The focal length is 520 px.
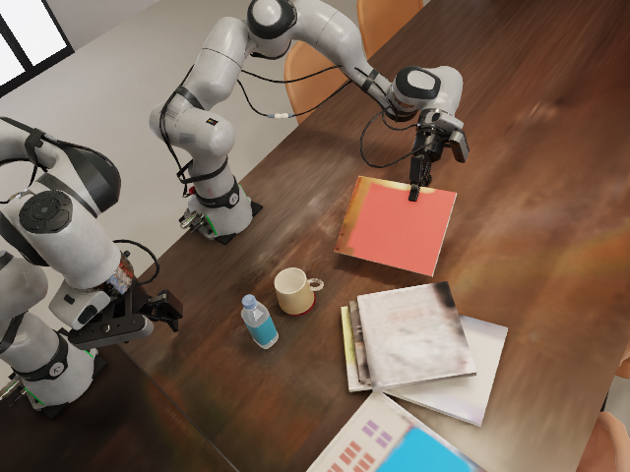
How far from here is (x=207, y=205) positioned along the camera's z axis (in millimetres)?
1455

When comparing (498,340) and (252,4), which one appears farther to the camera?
(252,4)

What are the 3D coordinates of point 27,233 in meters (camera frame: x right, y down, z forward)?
(-0.371, -0.003, 0.675)

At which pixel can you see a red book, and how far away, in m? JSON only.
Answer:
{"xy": [396, 224], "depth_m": 1.289}

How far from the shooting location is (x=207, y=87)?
1.291m

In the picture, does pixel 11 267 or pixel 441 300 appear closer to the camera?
pixel 11 267

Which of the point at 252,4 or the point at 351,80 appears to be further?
the point at 351,80

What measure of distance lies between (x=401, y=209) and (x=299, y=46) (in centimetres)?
114.4

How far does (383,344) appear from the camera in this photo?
3.706ft

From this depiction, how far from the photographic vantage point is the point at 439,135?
4.239ft

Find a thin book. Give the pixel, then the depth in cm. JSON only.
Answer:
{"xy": [347, 331], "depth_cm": 121.5}

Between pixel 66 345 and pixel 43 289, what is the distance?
0.215 meters

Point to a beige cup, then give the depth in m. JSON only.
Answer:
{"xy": [296, 296], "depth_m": 1.250}

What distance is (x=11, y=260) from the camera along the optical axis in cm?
104.1

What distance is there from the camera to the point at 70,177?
0.770 m

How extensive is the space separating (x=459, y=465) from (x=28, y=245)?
0.823 metres

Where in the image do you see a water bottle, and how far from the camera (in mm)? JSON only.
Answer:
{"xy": [258, 323], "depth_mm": 1167}

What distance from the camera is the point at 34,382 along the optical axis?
118.7 centimetres

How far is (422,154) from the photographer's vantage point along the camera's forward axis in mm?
1277

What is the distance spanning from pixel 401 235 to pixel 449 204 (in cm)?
13.7

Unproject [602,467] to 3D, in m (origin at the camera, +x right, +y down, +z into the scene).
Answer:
(0.558, 0.450, 1.015)
